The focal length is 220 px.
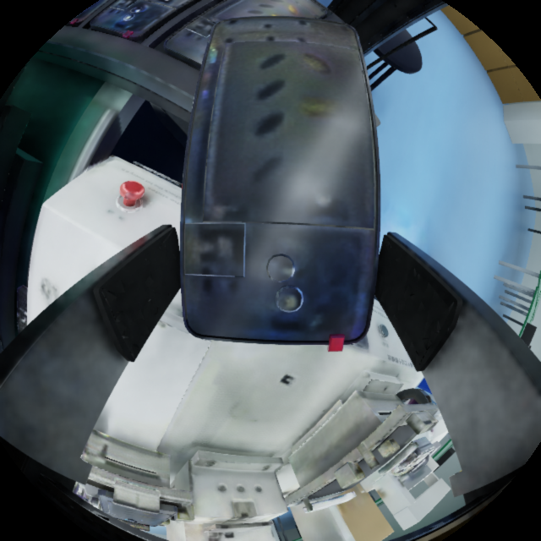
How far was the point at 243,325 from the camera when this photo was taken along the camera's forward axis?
82mm

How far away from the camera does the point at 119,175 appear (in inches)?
6.55

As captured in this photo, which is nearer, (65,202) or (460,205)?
(65,202)

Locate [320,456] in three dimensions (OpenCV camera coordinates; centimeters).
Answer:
(6.1, 22.4, 19.6)

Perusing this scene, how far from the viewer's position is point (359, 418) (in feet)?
0.62

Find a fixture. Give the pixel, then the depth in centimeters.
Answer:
(347, 427), 19.4 centimeters

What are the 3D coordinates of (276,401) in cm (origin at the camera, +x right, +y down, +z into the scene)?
(0.7, 14.2, 20.9)

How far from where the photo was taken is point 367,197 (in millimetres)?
72

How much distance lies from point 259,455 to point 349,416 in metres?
0.15

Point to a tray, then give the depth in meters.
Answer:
(148,94), 0.125 meters

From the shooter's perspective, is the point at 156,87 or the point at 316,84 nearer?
the point at 316,84

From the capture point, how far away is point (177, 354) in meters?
0.15

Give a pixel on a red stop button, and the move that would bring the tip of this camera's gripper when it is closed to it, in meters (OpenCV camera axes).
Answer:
[131,192], offset (-0.113, -0.057, 0.062)

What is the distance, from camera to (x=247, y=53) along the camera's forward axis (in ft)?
0.21

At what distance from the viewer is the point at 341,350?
8.0 centimetres

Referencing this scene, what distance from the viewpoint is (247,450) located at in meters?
0.23

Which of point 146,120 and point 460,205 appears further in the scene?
point 460,205

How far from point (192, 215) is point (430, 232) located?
1604 millimetres

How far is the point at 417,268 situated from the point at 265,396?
205 millimetres

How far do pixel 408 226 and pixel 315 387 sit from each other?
1.27m
